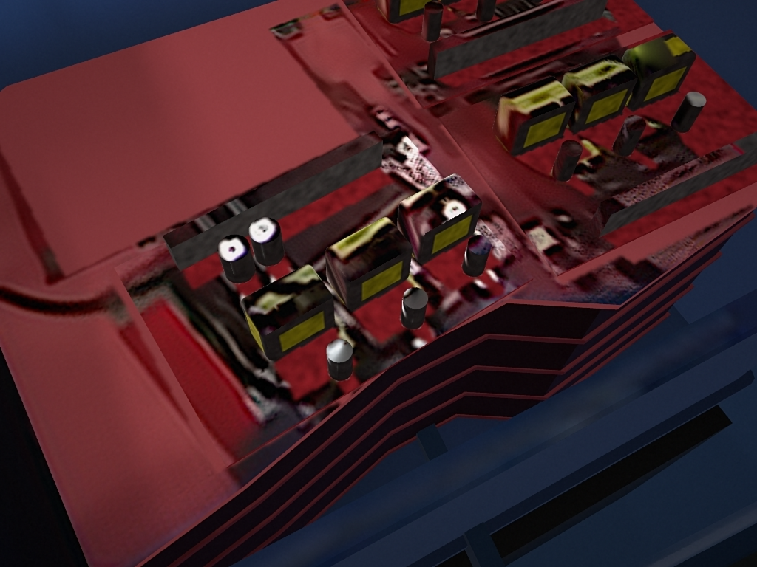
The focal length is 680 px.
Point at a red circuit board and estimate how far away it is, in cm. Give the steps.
Location: (349, 251)
Endpoints: (170, 367), (467, 184)
Apparent size = sqrt((467 - 170)^2 + (367 - 184)^2) = 349 px
True size ≈ 17.3 cm
Depth = focal length * true size / apparent size = 680 * 17.3 / 349 = 33.7 cm
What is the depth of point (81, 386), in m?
0.32
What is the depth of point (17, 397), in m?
0.44
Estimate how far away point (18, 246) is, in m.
0.36
